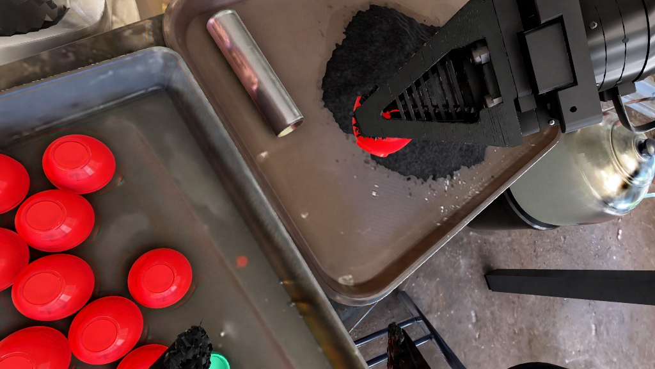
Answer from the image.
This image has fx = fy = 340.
The real width of the metal tube located at (x=240, y=58) is roughly 1.1 in.
Looking at the red container located at (x=61, y=159) and the metal tube located at (x=240, y=58), what sits nearer the lens is the red container.
The black stool located at (x=424, y=325) lies at roughly 26.8 in from the camera.
The actual distance between the black stool located at (x=424, y=325) and the red container located at (x=61, y=159) is close to 25.9 in.
